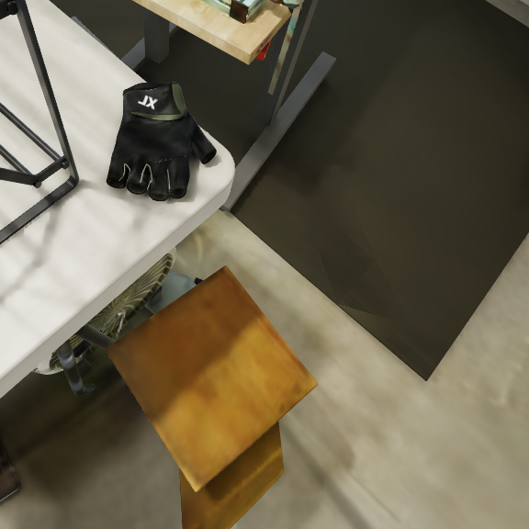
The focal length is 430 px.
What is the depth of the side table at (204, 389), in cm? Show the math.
Real span ≈ 40.2 cm
Edges: (153, 315), (271, 486)
Span in pixels = √((271 − 153)² + (486 − 315)²) = 208 px
Depth = focal length × real span ÷ span in pixels = 430 × 40.2 ÷ 208 = 83.1 cm
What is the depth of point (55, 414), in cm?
123.2
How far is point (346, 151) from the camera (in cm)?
171.1
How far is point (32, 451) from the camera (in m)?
1.188
